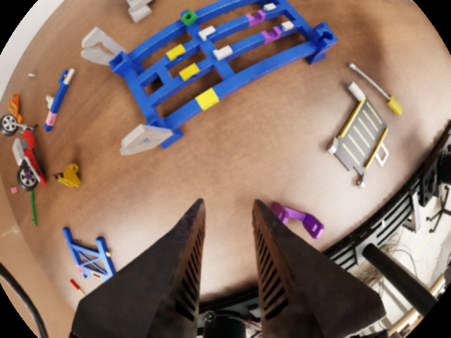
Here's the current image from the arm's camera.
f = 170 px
Which direction, left or right, aligns the end effector with the post?
left
Which of the bracket at 311,227 and the pin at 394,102 sits nearer to my fingertips?
bracket
How far left or right of the fingertips is the yellow bracket at 72,180 in mm? Count right as positive.
-221
Find the left/right offset of the spot at pixel 274,96 relative to the tips of the gripper. Give it in mm. Use signs: + is right.
52
Is the motorbike left or right of the robot hand?
left
How much does the wrist need to advance for the fingertips to be even with the yellow bracket at 72,180 in mm?
75
